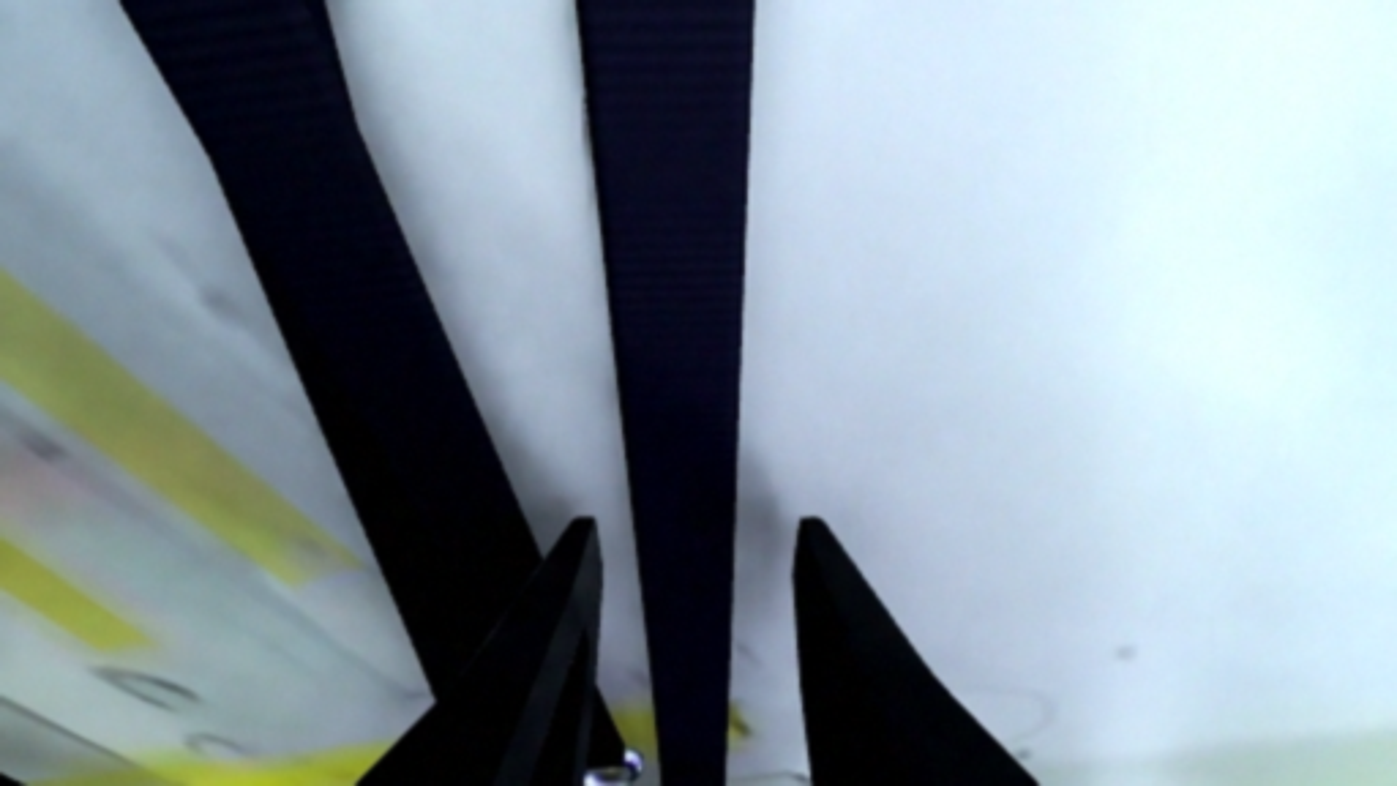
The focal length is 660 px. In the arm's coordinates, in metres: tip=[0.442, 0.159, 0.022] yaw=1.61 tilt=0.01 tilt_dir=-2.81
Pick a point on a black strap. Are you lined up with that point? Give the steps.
Black strap: pixel (634, 50)
Spot straight below the gripper: (697, 516)
Gap right in the picture ≈ -0.006 m
Gap up in the picture ≈ 0.067 m
Picture right, in the arm's axes = (cos(yaw), sin(yaw)) = (cos(1.61), sin(1.61)) = (-0.039, 0.999)
Picture up, in the arm's axes = (-sin(yaw), cos(yaw)) = (-0.999, -0.039)
Move = gap right × picture right + gap up × picture up = -0.006 × (-0.039, 0.999) + 0.067 × (-0.999, -0.039) = (-0.067, -0.009) m
Goal = tip + move = (0.442, 0.159) + (-0.067, -0.009) = (0.375, 0.150) m
Distance to move = √((-0.067)² + (-0.009)²) = 0.068 m
Lined up (within 0.02 m)? 0.068 ≥ 0.02, so no
